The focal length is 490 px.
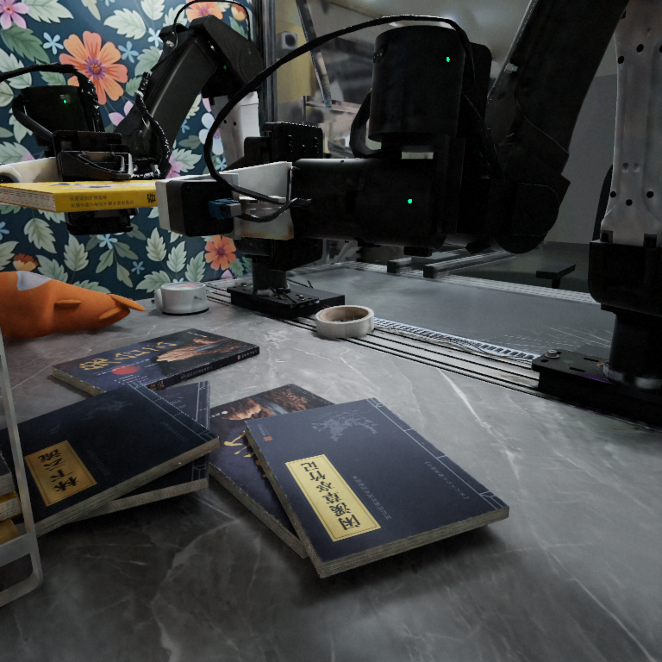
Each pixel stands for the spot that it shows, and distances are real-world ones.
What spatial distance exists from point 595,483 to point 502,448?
0.247ft

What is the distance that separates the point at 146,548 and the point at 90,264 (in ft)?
2.71

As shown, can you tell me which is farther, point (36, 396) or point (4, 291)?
point (4, 291)

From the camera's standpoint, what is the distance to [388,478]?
342 mm

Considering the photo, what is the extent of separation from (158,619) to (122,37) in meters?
1.04

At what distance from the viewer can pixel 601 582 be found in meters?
0.28

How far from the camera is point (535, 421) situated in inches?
18.74

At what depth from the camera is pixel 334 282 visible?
120.3 centimetres

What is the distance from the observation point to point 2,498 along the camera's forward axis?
0.904 feet

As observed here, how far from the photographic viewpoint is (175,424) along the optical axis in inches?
15.73

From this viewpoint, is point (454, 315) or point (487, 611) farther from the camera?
point (454, 315)

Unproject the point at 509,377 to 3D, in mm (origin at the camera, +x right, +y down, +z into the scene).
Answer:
(213, 55, 582)

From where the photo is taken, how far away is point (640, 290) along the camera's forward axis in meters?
0.43

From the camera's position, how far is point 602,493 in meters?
0.36

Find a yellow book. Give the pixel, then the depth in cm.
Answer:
(83, 192), 31.7 cm

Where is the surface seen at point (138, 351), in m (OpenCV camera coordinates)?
(-0.254, 0.027, 0.644)

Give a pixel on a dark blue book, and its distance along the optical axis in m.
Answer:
[59, 471], 0.354 m

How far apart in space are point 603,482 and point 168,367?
0.46 metres

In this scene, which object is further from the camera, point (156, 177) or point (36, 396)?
point (156, 177)
